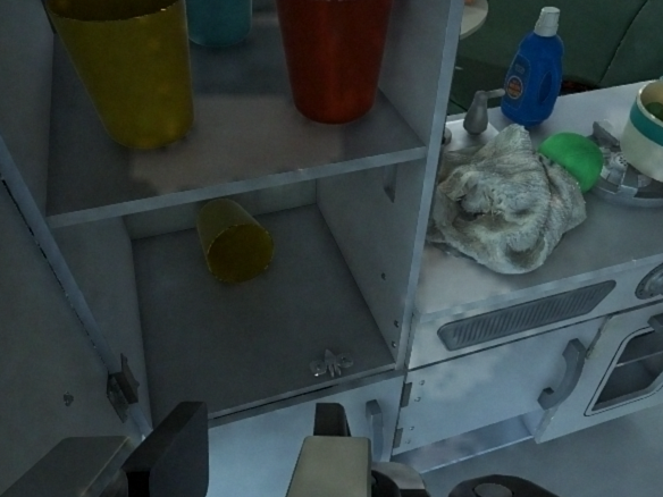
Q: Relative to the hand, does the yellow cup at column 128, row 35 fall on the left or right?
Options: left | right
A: left
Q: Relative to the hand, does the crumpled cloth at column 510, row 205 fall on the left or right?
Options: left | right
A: right
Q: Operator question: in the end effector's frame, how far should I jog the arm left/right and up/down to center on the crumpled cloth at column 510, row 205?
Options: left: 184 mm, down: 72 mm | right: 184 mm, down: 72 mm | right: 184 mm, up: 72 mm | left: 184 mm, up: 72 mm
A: right: 184 mm, up: 72 mm
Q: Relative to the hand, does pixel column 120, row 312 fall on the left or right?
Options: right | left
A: left
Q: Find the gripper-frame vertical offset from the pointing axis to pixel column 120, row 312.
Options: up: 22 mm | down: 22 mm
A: down: 22 mm
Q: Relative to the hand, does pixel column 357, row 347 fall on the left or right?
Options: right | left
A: right
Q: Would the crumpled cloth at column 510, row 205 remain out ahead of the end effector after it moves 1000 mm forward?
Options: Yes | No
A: No
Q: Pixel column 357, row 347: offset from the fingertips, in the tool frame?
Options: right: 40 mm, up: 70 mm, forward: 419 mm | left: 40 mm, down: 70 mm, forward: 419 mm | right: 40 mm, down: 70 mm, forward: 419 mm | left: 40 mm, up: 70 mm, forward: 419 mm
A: right: 40 mm, down: 70 mm, forward: 419 mm
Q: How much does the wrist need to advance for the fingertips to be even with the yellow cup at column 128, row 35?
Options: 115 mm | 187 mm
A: 187 mm
